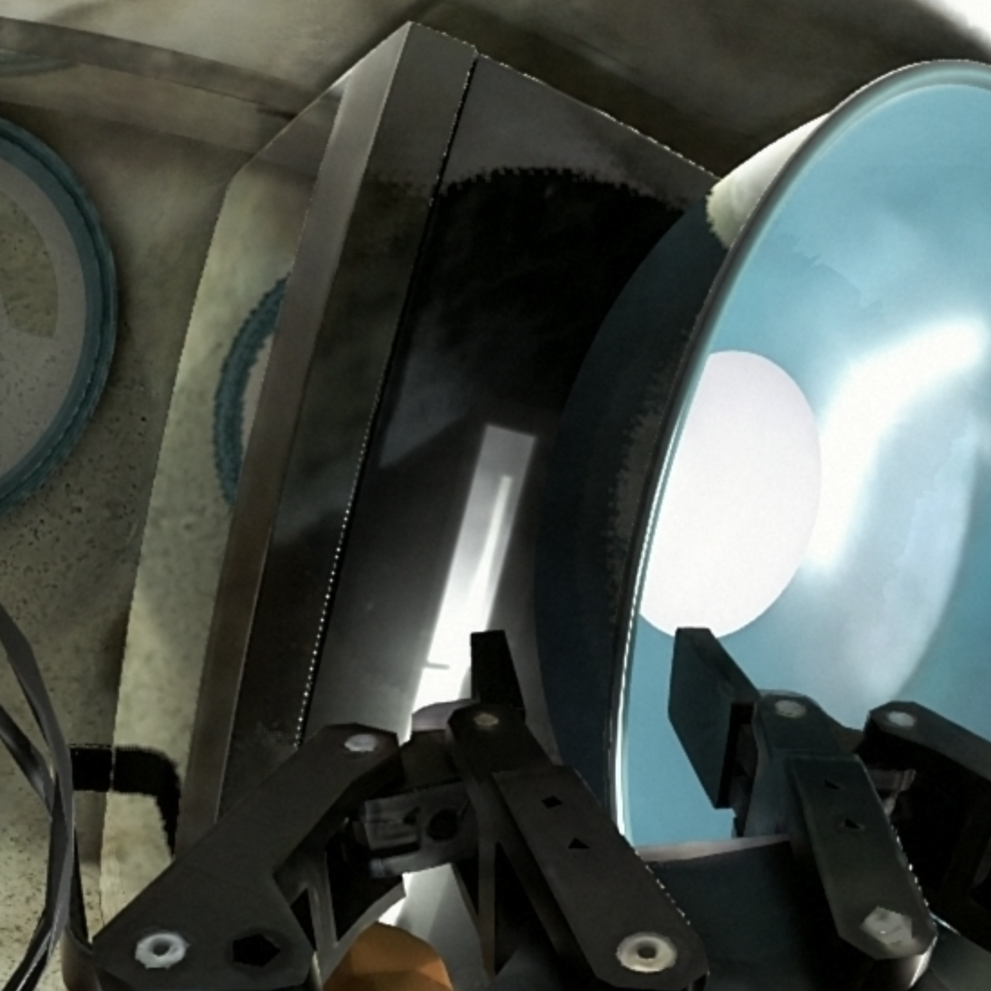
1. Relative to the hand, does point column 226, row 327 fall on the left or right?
left
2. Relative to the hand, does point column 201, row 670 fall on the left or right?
left
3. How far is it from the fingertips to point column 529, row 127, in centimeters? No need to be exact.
about 18 cm
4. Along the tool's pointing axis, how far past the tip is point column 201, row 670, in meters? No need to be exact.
about 0.09 m
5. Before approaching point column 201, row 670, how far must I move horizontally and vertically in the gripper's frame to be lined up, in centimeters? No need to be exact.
11 cm to the left; 4 cm down
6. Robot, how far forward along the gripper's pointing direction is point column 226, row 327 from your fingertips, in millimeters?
about 185 mm
